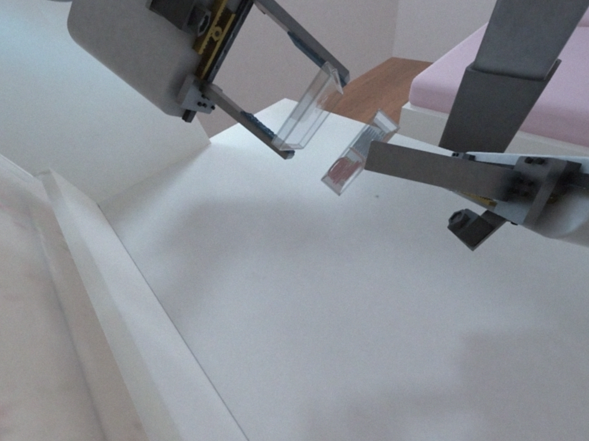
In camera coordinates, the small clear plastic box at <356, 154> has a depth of 5.7 inches.
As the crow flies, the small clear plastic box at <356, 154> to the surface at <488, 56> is 18.2 inches.
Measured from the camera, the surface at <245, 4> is 6.9 inches away.
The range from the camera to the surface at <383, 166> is 5.3 inches.
